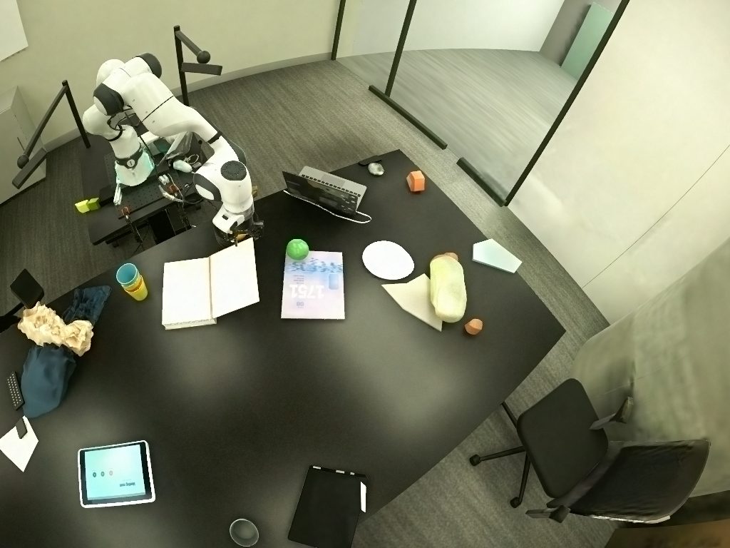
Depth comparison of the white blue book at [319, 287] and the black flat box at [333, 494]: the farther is the white blue book.
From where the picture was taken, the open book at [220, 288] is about 109 centimetres away.
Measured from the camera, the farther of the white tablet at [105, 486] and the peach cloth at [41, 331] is the peach cloth.
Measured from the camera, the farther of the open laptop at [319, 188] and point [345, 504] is the open laptop at [319, 188].
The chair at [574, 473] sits 125 centimetres from the camera.
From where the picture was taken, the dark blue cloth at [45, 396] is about 78 centimetres away.
